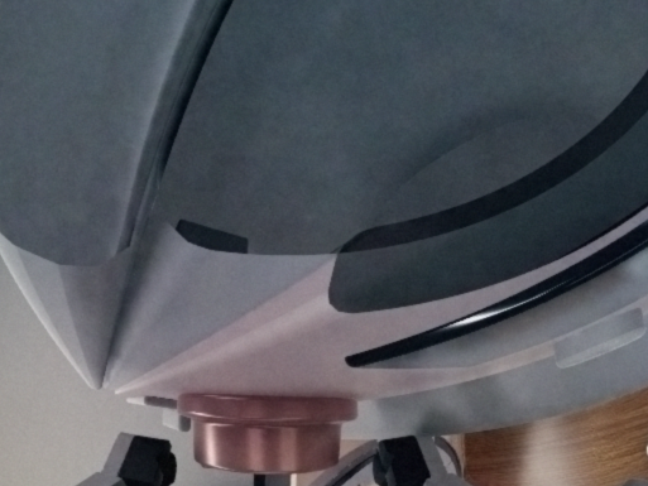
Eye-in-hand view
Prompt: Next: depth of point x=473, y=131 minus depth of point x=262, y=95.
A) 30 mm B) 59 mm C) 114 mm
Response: A) 30 mm

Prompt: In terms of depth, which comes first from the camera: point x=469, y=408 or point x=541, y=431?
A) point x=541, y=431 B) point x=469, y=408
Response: B) point x=469, y=408

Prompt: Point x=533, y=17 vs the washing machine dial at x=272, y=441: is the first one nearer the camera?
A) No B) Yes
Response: A) No

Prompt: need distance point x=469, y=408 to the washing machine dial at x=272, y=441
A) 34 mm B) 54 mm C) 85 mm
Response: B) 54 mm

